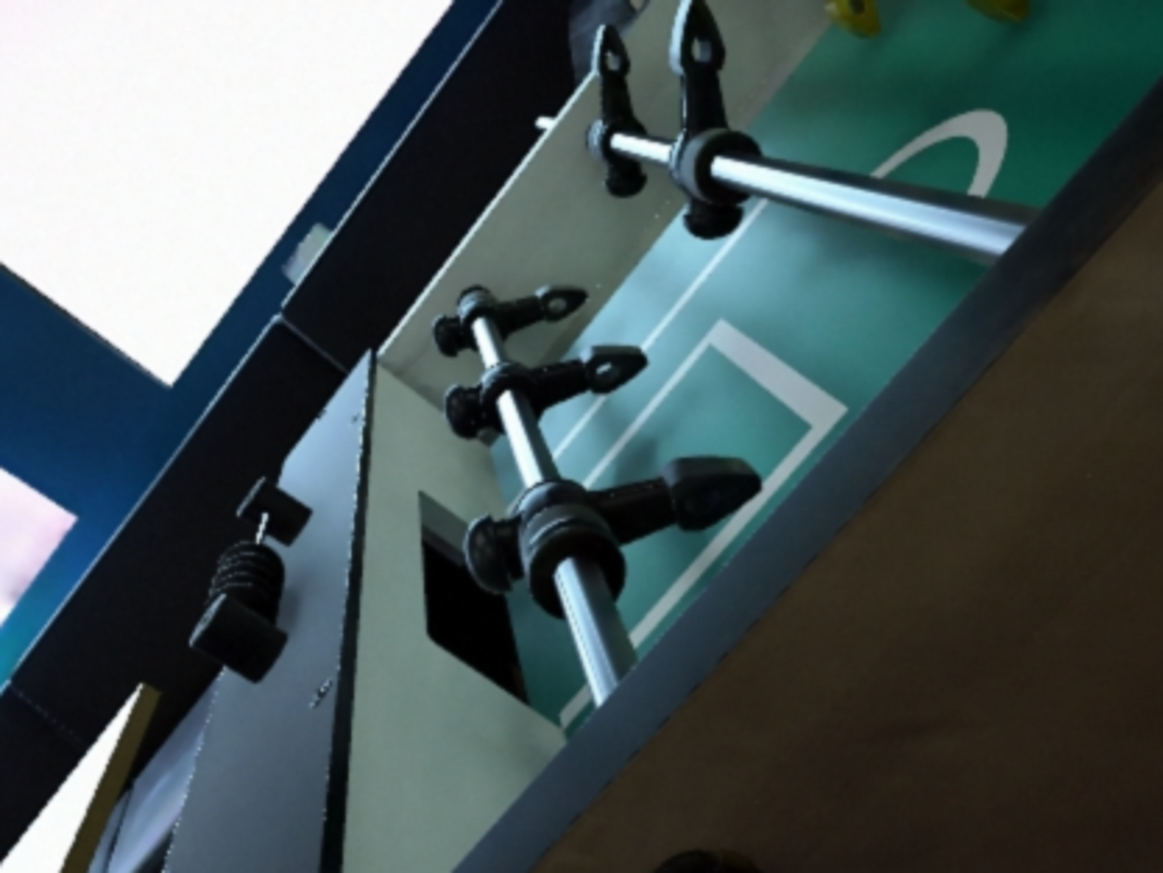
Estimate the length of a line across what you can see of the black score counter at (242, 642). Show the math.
True size ≈ 3.5 cm
Opposite edges: (203, 617), (275, 663)
Size in pixels = √((275 − 203)² + (663 − 617)²) = 85 px
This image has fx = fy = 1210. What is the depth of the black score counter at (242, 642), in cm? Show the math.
Distance from the camera = focal length × true size / size in pixels = 1210 × 3.5 / 85 = 49.8 cm
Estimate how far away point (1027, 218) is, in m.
0.276
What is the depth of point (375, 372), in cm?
86.1
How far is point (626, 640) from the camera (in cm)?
33.8
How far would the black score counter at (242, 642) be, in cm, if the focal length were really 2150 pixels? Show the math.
Distance from the camera = focal length × true size / size in pixels = 2150 × 3.5 / 85 = 88.5 cm
